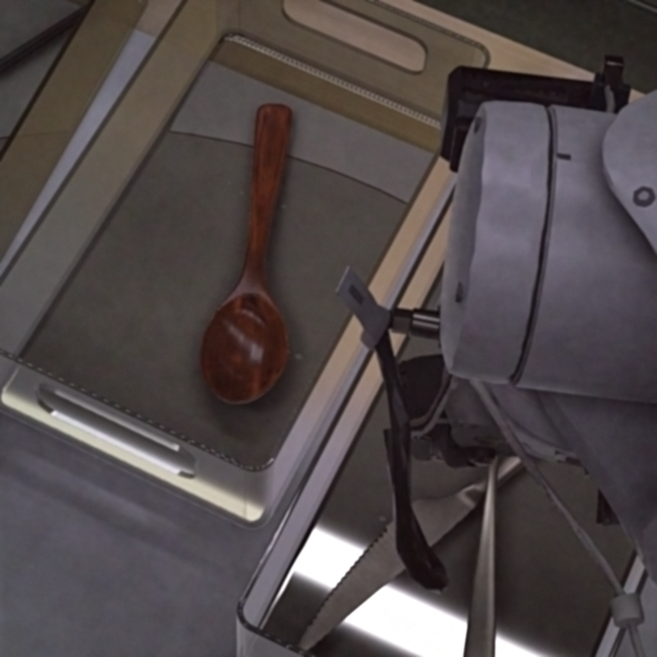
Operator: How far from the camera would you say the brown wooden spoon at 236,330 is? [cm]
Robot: 87.9 cm
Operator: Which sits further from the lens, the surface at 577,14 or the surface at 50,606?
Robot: the surface at 577,14
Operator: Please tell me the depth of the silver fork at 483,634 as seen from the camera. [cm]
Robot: 80.6 cm
